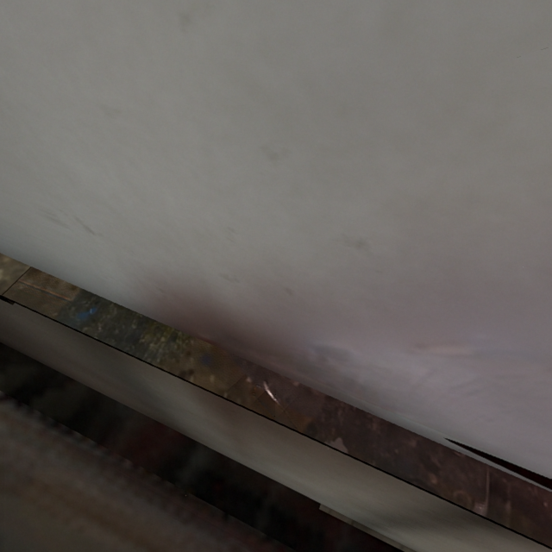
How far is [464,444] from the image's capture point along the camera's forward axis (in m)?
0.35

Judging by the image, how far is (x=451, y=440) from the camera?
1.150 ft

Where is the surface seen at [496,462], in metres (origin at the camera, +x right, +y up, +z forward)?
(0.207, -0.176, 0.343)

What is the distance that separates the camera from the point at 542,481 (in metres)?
0.33

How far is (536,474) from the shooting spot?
329mm

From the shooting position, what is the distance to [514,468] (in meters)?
0.34

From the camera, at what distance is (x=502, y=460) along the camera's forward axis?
0.34 metres

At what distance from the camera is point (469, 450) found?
1.147 feet

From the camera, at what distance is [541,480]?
330 millimetres

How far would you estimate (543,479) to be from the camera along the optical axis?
328 mm
